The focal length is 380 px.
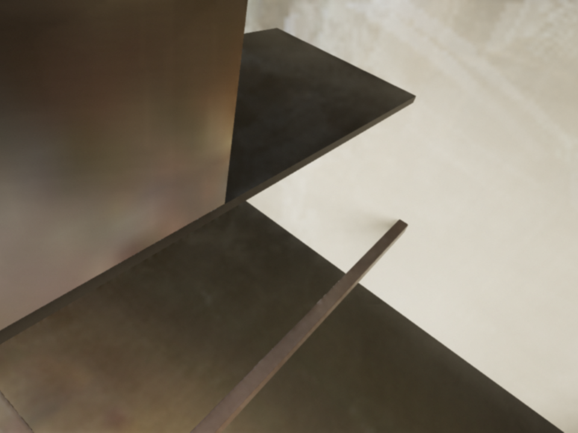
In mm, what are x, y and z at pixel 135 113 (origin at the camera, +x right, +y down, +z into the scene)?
(-105, -71, 267)

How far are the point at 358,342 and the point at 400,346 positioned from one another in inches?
4.53

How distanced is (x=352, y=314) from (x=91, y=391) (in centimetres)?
63.3

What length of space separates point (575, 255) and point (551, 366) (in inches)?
11.74

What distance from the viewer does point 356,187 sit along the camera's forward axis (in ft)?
3.219

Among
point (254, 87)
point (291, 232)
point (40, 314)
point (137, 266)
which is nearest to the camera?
point (40, 314)

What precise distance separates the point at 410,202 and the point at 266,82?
44.3 cm

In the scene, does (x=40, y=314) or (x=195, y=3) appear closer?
(x=195, y=3)

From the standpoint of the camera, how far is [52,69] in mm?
209

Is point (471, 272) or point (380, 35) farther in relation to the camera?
point (471, 272)

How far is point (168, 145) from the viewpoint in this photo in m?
0.308

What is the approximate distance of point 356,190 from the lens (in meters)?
0.987

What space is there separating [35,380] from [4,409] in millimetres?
328

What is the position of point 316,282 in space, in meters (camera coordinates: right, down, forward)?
(0.081, 0.189, 1.101)

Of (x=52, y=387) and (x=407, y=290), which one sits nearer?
(x=52, y=387)

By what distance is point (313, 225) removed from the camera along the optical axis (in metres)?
1.143

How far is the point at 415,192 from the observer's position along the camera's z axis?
34.71 inches

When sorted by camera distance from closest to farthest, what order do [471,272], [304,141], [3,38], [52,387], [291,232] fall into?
[3,38] → [304,141] → [52,387] → [471,272] → [291,232]

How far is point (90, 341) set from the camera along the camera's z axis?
85.4cm

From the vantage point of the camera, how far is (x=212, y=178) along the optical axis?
382 mm

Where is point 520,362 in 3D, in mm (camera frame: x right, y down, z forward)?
(549, 346, 904)

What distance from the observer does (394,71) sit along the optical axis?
0.790 m

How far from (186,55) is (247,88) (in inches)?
15.64
